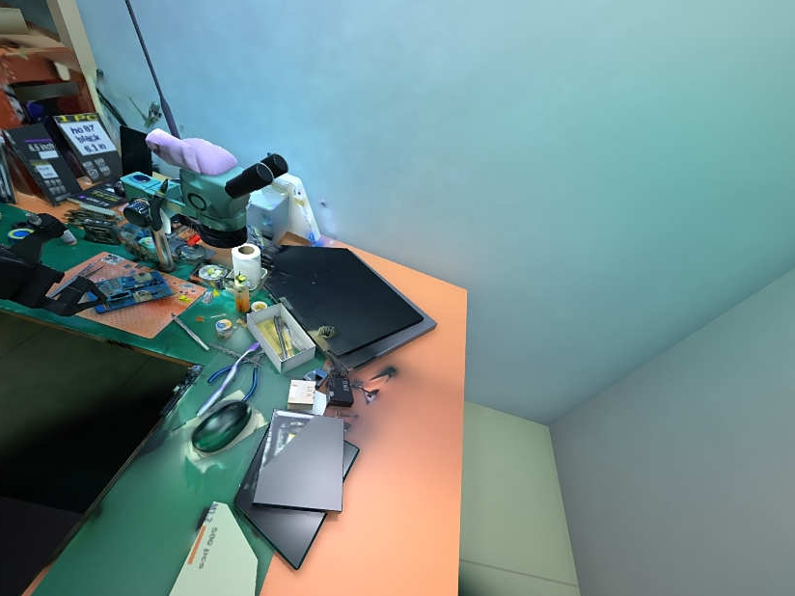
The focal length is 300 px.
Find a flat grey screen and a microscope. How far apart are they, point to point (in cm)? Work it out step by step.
Flat grey screen: pixel (290, 446), depth: about 55.9 cm
Microscope: pixel (205, 206), depth: about 57.8 cm
Difference in the image plane: about 49.0 cm
Depth difference = 57.8 - 55.9 = 1.9 cm
Distance = sqrt(difference in the image plane^2 + depth difference^2) = sqrt(49.0^2 + 1.9^2) = 49.0 cm
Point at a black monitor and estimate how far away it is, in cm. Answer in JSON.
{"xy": [346, 291], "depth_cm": 87.3}
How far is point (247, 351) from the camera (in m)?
0.675
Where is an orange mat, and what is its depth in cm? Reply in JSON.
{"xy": [150, 312], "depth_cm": 66.9}
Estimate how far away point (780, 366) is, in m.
0.907
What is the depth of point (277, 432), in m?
0.566
